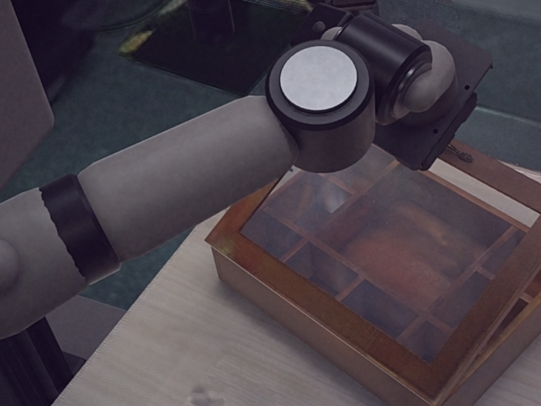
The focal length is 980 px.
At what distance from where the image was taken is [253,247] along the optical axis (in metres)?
0.847

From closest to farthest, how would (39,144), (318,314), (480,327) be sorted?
(480,327), (318,314), (39,144)

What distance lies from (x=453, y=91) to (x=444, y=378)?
21.4 cm

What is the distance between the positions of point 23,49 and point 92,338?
71.9 cm

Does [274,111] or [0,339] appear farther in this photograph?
[0,339]

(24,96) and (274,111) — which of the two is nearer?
(274,111)

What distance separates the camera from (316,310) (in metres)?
0.800

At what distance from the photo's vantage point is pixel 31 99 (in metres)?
0.972

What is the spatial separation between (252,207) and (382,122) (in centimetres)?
26.1

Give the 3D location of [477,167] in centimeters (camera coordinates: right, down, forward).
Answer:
(16.9, -2.9, 80.1)

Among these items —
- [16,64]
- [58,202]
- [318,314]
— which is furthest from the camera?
[16,64]

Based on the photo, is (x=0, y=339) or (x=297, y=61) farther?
(x=0, y=339)

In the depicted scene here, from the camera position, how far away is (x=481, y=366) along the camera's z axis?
0.763 meters

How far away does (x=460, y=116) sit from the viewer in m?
0.733

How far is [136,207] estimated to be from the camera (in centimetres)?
54.9

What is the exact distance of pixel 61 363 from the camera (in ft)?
4.476

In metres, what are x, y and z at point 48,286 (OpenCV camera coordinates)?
(-0.124, 0.046, 0.544)

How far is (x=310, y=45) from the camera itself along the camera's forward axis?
1.907 ft

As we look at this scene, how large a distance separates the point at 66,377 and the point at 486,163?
79.9 centimetres

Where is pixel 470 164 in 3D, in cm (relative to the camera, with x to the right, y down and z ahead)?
(16.4, -3.1, 80.5)

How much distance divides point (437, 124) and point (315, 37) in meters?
0.115

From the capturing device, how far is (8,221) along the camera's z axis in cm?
54.2

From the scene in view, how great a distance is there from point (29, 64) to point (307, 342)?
1.268 ft
